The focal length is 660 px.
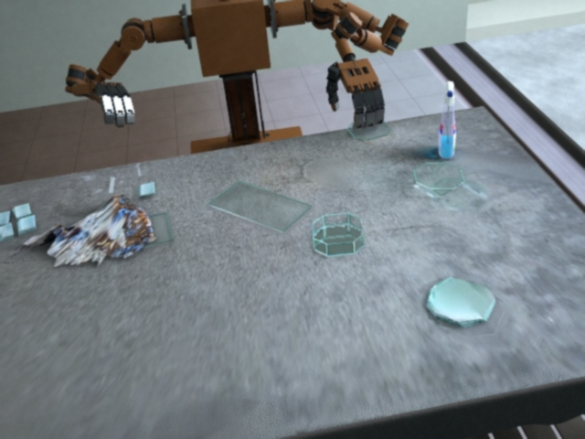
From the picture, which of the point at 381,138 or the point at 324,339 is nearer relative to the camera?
the point at 324,339

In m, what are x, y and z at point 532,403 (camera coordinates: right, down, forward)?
(0.524, 0.402, 1.448)

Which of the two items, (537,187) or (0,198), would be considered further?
(0,198)

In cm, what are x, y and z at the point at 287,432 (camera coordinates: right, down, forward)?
(-1.1, 44.6, 139.4)

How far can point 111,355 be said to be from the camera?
161.7 centimetres

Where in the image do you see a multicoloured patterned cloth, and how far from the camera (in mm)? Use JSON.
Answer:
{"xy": [86, 241], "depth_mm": 1984}

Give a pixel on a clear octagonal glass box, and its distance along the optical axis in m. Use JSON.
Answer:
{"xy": [351, 239], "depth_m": 1.900}

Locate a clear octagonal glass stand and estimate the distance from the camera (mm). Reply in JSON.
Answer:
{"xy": [445, 174], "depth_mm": 2070}

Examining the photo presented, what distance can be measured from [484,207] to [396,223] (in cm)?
27.4

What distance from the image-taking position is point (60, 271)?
6.245 ft

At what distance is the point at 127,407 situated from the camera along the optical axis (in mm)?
1483

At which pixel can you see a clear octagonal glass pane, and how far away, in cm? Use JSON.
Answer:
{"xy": [381, 132], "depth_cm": 239.0}

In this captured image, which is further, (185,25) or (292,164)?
(185,25)

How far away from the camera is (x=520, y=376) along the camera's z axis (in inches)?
57.42

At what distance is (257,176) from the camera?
222.9 cm

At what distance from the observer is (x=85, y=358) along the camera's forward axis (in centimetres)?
161.8

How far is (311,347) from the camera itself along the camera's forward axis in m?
1.582

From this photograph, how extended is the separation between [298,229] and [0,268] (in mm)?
879

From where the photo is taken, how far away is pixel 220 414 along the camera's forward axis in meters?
1.445

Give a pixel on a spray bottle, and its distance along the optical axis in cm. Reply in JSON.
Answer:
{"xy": [444, 147], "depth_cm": 218.1}

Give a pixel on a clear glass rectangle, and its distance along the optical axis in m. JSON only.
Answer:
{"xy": [231, 199], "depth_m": 2.116}

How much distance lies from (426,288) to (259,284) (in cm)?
44.0

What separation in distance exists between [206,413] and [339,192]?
89.7 cm
